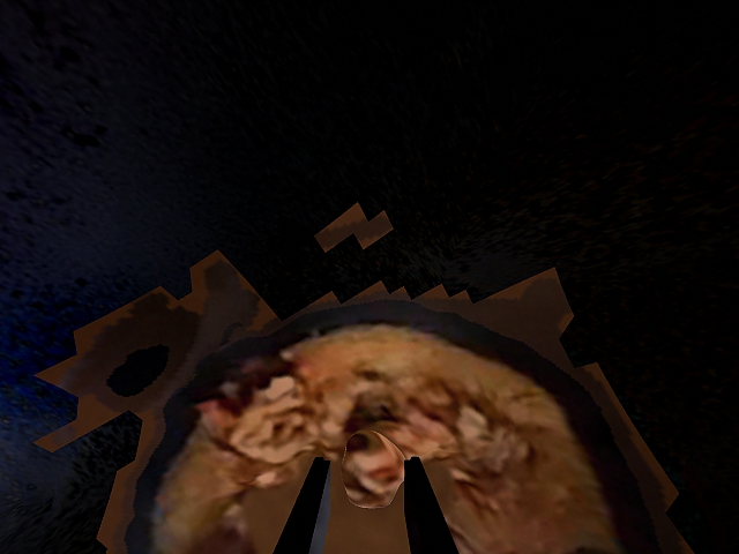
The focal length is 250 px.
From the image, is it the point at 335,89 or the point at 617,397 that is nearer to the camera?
the point at 335,89

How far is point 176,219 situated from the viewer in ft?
0.27

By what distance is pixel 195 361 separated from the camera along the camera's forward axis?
0.11 m

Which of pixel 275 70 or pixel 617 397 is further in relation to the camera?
pixel 617 397

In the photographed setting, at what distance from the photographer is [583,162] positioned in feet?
0.22

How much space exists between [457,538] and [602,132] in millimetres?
162

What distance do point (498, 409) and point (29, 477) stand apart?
7.34 inches

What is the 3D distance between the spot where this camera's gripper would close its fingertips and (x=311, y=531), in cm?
3.9

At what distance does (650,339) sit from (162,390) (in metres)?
0.19

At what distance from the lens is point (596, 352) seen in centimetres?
9.0

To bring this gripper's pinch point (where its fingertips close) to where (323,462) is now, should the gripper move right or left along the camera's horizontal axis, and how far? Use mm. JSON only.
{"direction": "left", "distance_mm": 19}

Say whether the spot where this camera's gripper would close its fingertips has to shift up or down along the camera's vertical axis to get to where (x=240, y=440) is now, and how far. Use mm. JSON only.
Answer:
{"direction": "up", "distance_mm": 19}

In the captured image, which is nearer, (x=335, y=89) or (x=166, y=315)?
(x=335, y=89)

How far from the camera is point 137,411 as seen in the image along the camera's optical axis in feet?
0.35

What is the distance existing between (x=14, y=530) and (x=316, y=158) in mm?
180

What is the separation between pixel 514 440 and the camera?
0.10 metres

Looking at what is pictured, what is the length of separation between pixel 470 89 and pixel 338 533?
0.18 meters

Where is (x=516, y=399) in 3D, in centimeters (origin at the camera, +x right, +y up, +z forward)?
(6.2, -5.2, 10.5)

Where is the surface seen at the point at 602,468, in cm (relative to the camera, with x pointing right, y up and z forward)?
(9.2, -7.5, 9.8)

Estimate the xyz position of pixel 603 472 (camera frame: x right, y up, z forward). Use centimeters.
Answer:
(9.2, -7.7, 9.8)

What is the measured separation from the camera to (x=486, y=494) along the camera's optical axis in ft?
0.35

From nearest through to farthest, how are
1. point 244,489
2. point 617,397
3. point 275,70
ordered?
point 275,70, point 617,397, point 244,489

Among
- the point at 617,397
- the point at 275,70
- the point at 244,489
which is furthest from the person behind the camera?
the point at 244,489

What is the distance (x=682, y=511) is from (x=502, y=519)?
61 mm

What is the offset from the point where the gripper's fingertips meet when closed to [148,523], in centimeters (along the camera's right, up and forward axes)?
(-9.8, -1.9, 0.2)

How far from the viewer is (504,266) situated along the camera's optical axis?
0.09 m

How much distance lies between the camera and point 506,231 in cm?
8.3
